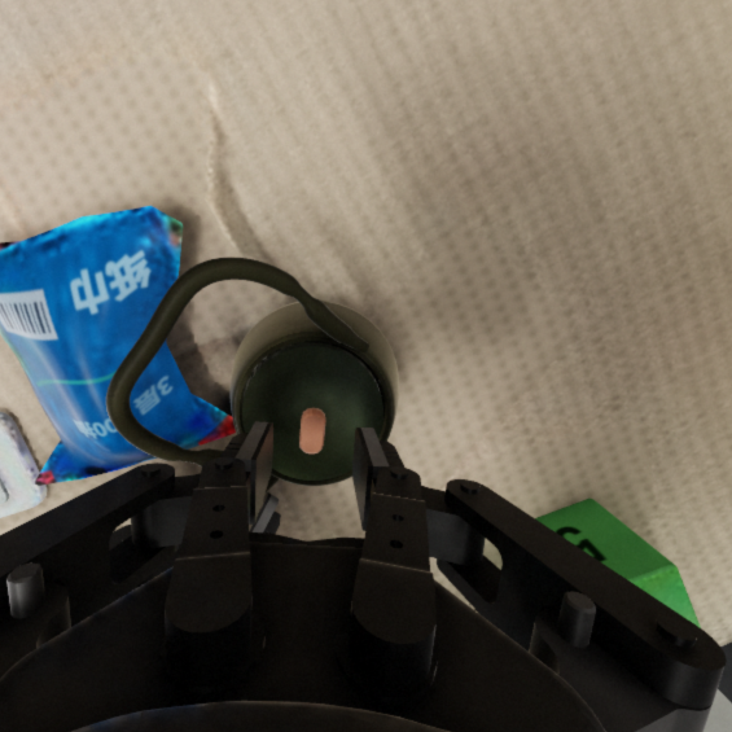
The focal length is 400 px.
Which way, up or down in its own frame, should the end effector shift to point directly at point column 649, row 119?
up
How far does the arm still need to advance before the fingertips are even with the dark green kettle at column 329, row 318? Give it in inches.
0.8
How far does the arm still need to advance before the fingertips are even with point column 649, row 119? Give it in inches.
3.7
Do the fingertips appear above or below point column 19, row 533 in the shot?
above
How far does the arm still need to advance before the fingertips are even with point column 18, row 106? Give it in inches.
3.6
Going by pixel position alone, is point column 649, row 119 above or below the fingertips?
above
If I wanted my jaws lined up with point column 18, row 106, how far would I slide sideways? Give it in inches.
6.3 left
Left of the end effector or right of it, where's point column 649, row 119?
right
